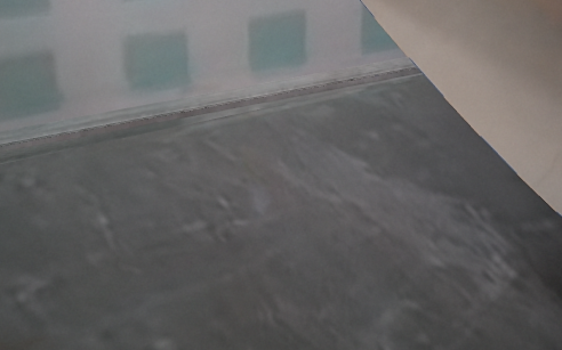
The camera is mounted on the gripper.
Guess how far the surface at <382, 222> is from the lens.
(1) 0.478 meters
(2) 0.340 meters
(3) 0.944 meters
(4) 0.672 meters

(2) 0.340 meters

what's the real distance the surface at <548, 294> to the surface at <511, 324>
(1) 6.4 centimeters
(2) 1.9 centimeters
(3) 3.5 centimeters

(2) 1.9 centimeters

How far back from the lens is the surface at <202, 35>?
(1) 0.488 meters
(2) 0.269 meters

(1) 0.488 meters

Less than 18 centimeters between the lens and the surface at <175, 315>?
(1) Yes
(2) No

(2) No

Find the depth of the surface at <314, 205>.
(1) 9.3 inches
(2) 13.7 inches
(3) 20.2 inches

(2) 13.7 inches

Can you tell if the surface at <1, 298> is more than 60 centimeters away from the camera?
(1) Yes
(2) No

(2) No

